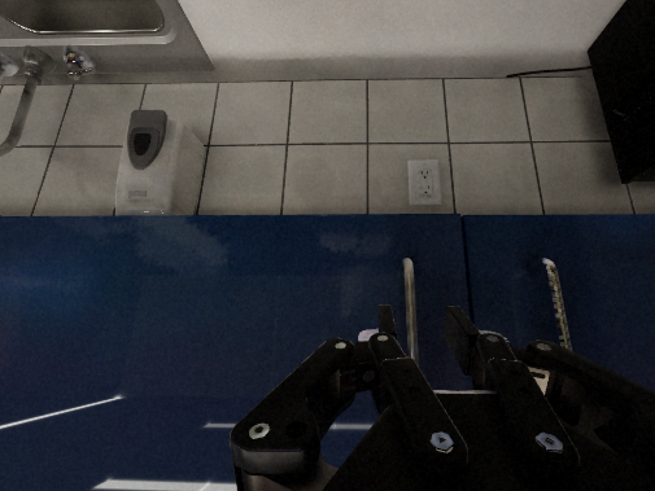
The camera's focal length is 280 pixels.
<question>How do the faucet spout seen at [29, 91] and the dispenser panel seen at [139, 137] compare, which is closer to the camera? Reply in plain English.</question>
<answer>Pretty sure it's the dispenser panel.</answer>
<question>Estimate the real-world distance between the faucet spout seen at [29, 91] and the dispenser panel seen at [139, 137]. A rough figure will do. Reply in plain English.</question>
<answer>Roughly 36 centimeters.</answer>
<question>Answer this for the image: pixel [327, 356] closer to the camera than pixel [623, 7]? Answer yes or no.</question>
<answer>yes</answer>
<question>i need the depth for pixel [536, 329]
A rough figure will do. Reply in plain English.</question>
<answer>Approximately 20 centimeters.</answer>
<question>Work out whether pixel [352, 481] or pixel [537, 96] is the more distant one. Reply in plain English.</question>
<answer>It would be pixel [537, 96].</answer>
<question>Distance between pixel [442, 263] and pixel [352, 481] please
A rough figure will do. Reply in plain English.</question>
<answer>Straight line: 19 centimeters.</answer>
